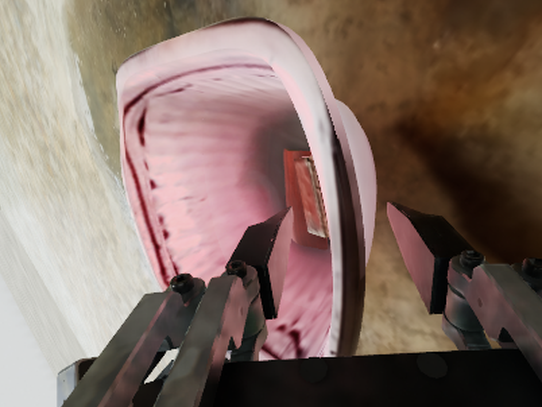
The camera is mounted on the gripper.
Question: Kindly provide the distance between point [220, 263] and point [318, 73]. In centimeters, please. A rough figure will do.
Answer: 23

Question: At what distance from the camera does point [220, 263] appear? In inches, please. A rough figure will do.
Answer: 11

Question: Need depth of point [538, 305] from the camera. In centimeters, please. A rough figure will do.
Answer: 4

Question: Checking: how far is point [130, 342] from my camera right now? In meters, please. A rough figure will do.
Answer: 0.05

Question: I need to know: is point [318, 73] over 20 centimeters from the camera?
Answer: No

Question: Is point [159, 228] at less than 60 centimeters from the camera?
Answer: Yes

